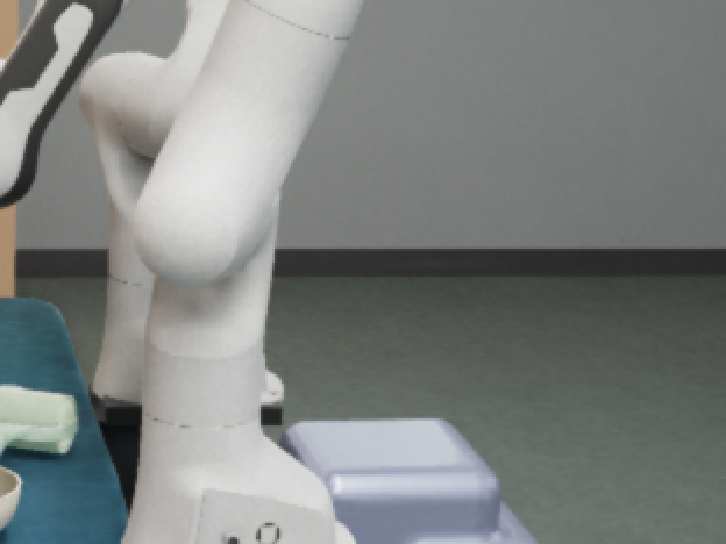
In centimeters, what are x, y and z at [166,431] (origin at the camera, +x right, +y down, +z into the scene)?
(-18.0, 14.6, 193.0)

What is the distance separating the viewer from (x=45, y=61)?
190.5 centimetres

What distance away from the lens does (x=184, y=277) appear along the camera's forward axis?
182.3 cm

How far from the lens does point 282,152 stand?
1.86 meters

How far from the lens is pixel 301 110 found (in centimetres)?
186.0

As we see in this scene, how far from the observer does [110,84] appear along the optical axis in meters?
2.39

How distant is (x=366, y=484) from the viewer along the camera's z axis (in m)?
2.20

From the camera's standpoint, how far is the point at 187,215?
1.80m

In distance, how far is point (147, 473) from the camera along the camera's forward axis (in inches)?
76.94

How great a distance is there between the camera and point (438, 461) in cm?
224.9
